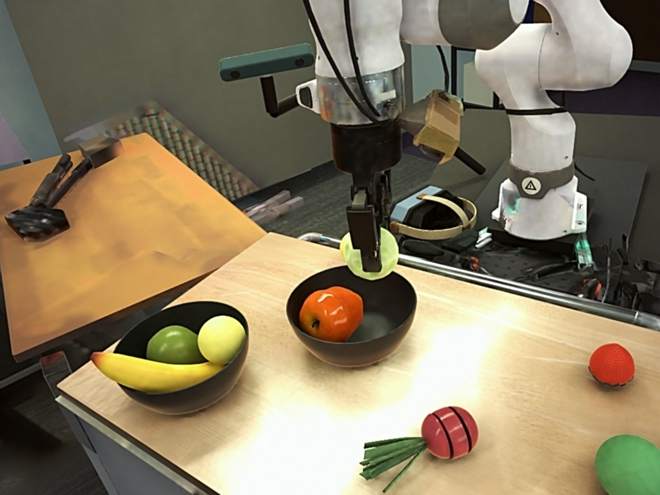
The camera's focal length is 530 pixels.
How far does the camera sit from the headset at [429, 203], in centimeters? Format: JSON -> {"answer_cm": 118.1}
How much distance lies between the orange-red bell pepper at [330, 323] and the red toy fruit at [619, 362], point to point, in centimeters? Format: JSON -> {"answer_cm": 32.8}
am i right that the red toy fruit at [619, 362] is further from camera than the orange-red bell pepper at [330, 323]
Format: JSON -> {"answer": false}
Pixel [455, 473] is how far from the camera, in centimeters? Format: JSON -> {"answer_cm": 52.7}
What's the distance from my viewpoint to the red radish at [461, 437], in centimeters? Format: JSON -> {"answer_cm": 51.6}
